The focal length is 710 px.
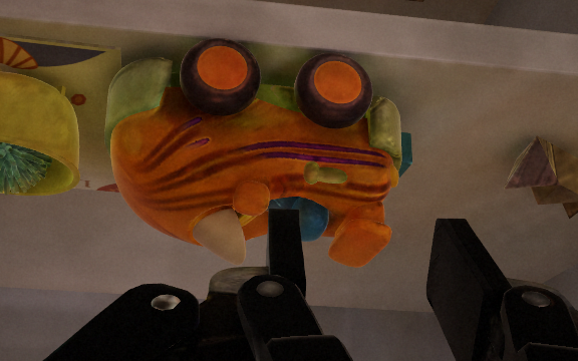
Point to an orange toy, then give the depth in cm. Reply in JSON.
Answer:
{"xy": [296, 153], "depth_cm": 26.9}

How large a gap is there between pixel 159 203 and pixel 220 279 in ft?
0.435

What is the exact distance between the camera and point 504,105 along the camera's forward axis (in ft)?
0.998

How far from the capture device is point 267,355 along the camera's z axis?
10.5 centimetres

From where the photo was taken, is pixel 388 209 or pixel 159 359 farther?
pixel 388 209

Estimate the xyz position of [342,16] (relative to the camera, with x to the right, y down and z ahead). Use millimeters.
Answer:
(21, -64, 275)

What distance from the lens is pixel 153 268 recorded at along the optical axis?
54.2 cm

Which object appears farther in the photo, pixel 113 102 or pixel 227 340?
pixel 113 102

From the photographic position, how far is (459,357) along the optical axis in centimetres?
15.1

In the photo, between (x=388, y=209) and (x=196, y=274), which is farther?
(x=196, y=274)

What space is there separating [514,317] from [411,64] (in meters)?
0.168

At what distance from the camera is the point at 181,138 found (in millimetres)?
253

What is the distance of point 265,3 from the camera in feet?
0.894

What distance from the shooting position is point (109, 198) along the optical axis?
0.412 metres

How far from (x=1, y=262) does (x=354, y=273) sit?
0.270 m

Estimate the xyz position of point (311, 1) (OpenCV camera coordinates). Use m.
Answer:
(0.022, -0.175, 0.689)

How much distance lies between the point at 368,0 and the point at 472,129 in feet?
1.287

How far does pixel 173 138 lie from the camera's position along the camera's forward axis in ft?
0.829
